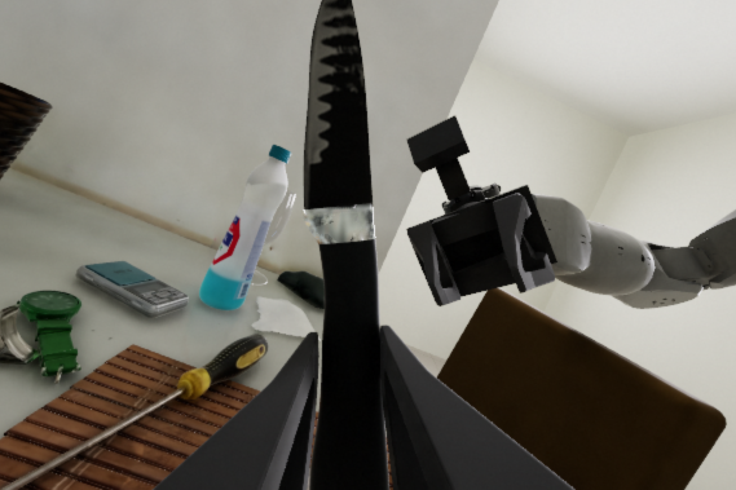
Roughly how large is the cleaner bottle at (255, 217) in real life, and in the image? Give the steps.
True span ≈ 23.9 cm
Edges: (215, 308), (280, 161)
Span in pixels = sqrt((280 - 215)^2 + (308 - 161)^2) = 161 px
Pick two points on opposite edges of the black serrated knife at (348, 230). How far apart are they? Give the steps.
True span ≈ 2.2 cm
Edges: (311, 232), (374, 230)
Span in pixels = sqrt((374 - 311)^2 + (232 - 230)^2) = 63 px
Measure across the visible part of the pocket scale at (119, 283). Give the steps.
True span ≈ 12.2 cm
Edges: (90, 264), (175, 310)
Span in pixels = sqrt((175 - 90)^2 + (310 - 264)^2) = 97 px
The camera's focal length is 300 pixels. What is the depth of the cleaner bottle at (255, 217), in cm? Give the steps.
Depth = focal length * true span / span in pixels = 300 * 23.9 / 161 = 44.5 cm
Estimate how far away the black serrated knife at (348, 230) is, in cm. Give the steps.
Depth = focal length * true span / span in pixels = 300 * 2.2 / 63 = 10.5 cm
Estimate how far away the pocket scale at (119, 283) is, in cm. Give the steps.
Depth = focal length * true span / span in pixels = 300 * 12.2 / 97 = 37.7 cm
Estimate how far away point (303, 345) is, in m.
0.094
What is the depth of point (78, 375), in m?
0.256
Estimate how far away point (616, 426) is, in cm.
34.8
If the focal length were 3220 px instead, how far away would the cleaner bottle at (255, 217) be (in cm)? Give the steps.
Depth = focal length * true span / span in pixels = 3220 * 23.9 / 161 = 478.0 cm
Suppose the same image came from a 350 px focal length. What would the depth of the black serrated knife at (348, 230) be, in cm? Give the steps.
Depth = focal length * true span / span in pixels = 350 * 2.2 / 63 = 12.2 cm
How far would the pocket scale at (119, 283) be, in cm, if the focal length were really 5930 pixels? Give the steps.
Depth = focal length * true span / span in pixels = 5930 * 12.2 / 97 = 745.8 cm
